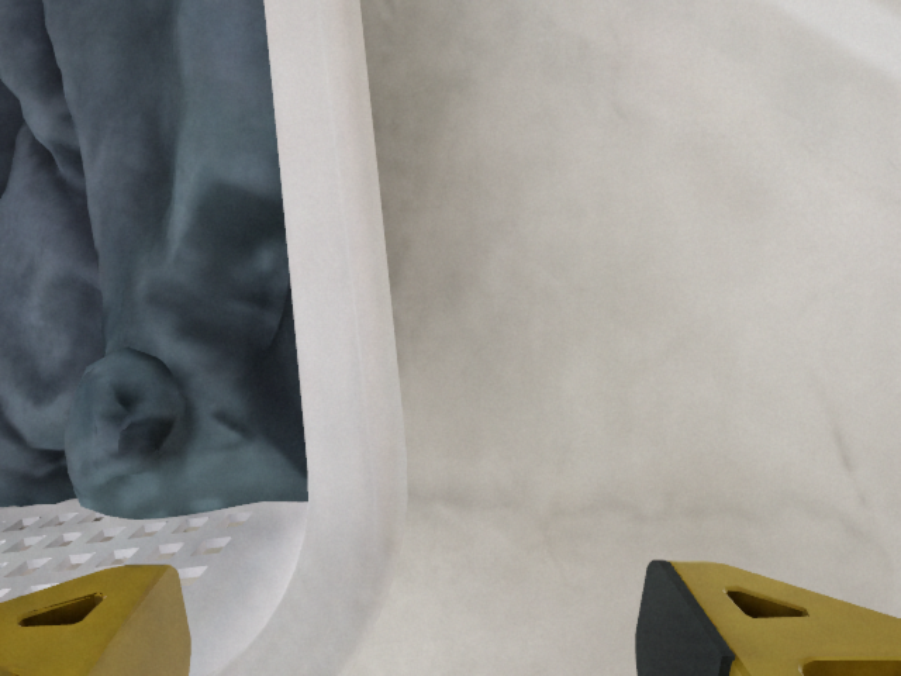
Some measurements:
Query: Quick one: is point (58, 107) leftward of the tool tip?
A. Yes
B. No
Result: A
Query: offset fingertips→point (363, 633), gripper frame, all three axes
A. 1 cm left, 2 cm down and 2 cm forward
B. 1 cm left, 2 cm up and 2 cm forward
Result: A
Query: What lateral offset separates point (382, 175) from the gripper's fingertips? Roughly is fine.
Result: 1 cm left.
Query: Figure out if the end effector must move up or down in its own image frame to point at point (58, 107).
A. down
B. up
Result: B
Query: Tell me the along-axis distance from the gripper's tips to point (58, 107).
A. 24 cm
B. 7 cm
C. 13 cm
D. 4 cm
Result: C
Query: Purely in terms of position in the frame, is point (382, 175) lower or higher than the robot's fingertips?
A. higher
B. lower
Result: A
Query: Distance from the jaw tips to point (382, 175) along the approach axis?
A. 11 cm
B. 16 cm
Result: B
